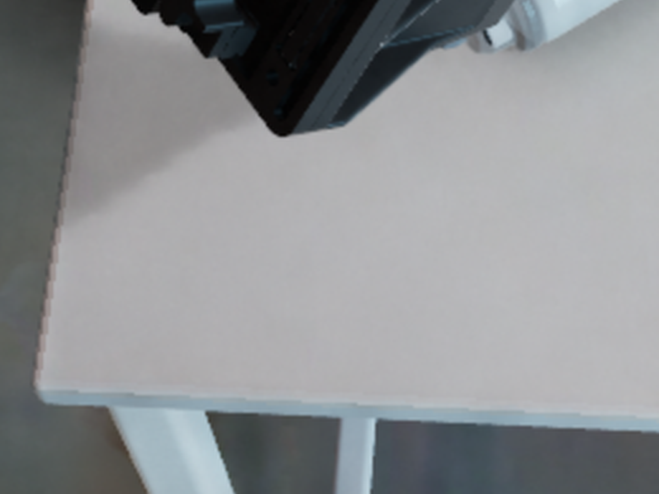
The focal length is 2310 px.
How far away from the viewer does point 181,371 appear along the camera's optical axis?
588 millimetres

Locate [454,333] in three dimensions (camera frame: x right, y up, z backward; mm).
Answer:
(32, -22, -585)

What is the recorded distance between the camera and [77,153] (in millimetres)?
615

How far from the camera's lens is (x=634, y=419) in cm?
57.3

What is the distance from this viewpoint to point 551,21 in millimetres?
593

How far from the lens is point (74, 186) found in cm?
61.1

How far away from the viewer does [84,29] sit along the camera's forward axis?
631mm

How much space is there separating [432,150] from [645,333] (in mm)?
75

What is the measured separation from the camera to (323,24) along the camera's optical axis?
0.451 meters

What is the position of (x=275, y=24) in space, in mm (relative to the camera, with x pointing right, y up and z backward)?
(-11, 45, -464)

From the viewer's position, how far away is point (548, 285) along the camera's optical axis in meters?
0.588

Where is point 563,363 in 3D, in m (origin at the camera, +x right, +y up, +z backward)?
(0.059, -0.029, -0.579)

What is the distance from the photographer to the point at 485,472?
1.369 m
